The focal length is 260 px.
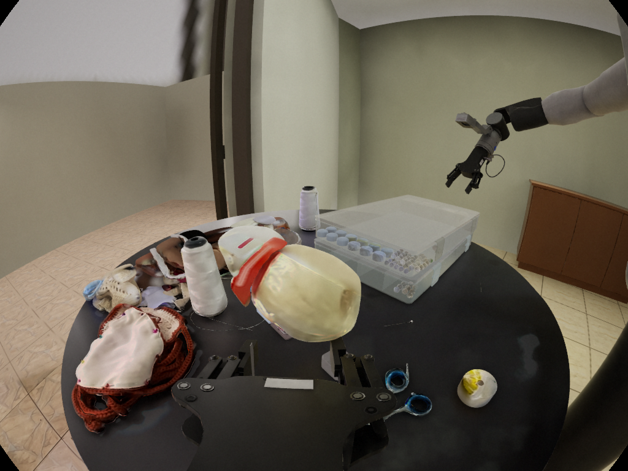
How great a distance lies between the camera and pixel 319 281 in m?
0.156

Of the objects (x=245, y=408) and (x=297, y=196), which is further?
(x=297, y=196)

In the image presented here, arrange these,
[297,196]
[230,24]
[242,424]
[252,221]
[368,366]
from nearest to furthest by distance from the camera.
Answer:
[242,424] → [368,366] → [252,221] → [230,24] → [297,196]

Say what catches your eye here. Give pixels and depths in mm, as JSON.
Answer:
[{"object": "white thread cone", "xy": [310, 199], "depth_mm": 623}, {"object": "large clear compartment case", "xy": [390, 285], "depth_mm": 381}, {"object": "clear bead organiser", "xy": [417, 242], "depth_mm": 366}]

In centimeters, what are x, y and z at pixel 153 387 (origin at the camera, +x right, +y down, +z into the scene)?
(-16.6, 15.6, 20.0)

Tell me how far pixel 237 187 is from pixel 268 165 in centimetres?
18.4

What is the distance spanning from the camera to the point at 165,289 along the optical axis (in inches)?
14.37

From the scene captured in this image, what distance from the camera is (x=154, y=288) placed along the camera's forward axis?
1.201 ft

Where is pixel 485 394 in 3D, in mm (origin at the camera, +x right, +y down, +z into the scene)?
(167, 155, 181)

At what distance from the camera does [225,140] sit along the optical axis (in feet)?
3.780

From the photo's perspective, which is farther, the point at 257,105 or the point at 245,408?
the point at 257,105

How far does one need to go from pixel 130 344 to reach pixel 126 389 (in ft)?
0.191

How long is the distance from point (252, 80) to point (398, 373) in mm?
1211

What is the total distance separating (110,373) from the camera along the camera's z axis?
185mm

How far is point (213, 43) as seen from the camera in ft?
3.046

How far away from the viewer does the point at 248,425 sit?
0.221 feet

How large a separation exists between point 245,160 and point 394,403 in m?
1.162

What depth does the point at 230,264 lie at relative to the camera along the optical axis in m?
0.150
